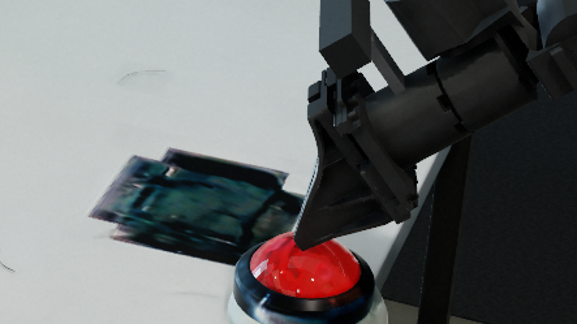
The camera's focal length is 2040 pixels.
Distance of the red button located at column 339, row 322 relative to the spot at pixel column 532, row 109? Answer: About 1.95 m
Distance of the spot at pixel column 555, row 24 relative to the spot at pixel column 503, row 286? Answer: About 1.59 m
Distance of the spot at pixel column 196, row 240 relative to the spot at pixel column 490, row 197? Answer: About 1.57 m
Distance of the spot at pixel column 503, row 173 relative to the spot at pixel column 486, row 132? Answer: About 0.13 m
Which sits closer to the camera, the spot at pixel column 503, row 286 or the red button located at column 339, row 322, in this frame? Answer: The red button located at column 339, row 322
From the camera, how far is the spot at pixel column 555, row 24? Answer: About 1.33 m
